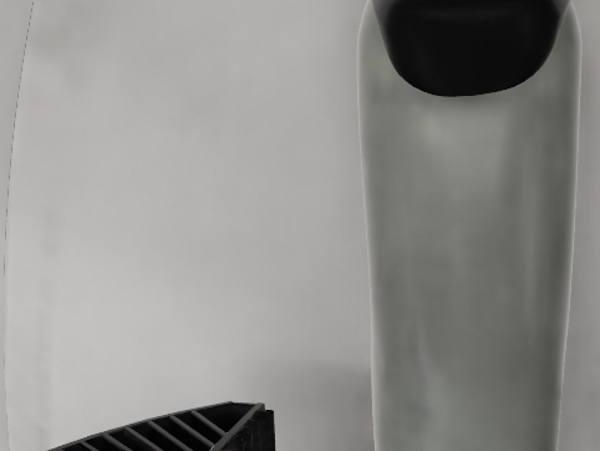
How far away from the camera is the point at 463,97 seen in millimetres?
73

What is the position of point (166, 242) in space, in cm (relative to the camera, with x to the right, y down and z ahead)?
(-3.0, 0.3, 14.7)

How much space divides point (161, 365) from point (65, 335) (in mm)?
27

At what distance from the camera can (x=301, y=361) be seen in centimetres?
15.4

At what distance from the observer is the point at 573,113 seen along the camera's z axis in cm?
7.4

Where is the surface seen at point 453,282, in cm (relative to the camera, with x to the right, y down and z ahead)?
(1.8, 0.7, 7.5)

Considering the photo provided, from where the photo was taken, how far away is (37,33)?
13.2 cm

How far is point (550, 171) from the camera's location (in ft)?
0.237

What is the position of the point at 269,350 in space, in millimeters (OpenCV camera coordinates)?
(-7, 29, 155)

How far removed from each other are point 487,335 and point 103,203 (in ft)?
0.324

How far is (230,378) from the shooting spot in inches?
6.31

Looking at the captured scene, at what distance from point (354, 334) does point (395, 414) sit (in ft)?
0.207

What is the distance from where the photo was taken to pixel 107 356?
16.4 centimetres

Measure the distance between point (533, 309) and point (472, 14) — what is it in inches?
1.38

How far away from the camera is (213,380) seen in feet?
0.530

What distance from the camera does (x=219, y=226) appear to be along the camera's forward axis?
143 mm
